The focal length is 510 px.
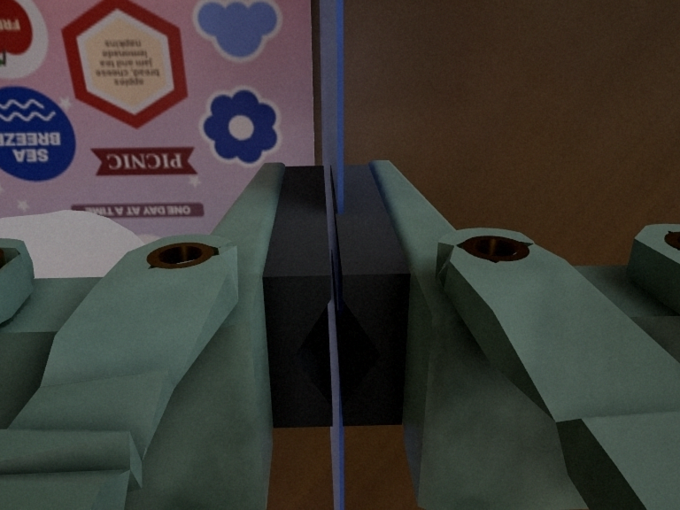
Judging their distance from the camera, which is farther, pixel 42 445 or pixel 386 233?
pixel 386 233

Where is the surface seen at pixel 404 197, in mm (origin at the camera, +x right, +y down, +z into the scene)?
(10, -9, 79)

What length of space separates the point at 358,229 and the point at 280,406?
0.081 feet

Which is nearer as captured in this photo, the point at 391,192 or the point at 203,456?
the point at 203,456

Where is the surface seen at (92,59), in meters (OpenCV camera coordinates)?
(-0.098, -0.077, 0.202)

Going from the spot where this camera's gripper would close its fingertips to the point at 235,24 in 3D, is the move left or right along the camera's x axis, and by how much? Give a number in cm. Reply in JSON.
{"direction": "left", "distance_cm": 3.8}

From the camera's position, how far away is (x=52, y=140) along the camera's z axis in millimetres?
214

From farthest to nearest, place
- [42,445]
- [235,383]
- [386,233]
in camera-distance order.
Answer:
1. [386,233]
2. [235,383]
3. [42,445]

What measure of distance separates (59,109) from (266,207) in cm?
17.8

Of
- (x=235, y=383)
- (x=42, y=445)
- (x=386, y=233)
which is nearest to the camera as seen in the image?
(x=42, y=445)

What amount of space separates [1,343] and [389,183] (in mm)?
59

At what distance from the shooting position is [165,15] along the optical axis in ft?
0.645

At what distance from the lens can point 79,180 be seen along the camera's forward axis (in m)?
0.222

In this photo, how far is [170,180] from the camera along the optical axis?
0.733 feet

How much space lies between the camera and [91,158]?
0.716 feet

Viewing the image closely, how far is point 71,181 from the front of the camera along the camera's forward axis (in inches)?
8.74

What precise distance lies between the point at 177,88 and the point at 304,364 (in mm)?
177

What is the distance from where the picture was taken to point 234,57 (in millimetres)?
204

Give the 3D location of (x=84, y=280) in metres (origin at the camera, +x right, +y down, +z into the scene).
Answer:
(-0.026, 0.003, 0.053)

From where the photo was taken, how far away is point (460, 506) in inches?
2.14

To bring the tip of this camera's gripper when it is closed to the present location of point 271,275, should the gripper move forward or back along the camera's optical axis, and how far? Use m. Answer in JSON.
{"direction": "back", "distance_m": 0.047}

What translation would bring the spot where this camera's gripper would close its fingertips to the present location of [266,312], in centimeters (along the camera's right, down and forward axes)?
(-0.6, 1.4, -4.6)

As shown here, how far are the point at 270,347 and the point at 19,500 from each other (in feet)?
0.124

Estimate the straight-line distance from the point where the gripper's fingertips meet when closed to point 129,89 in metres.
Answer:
0.145

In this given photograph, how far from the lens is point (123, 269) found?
0.044 meters

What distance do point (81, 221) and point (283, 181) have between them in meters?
0.175
